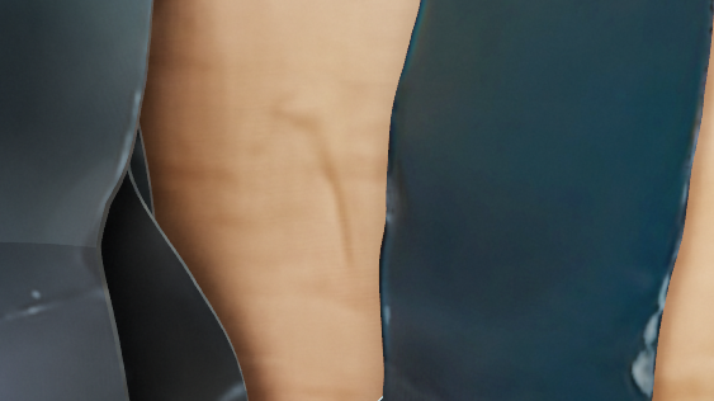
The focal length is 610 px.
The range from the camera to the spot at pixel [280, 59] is 123 millimeters.
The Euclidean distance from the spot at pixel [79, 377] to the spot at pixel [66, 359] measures 4 millimeters.
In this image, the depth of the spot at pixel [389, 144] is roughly 116 millimeters.
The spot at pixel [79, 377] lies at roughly 122 millimeters from the camera.
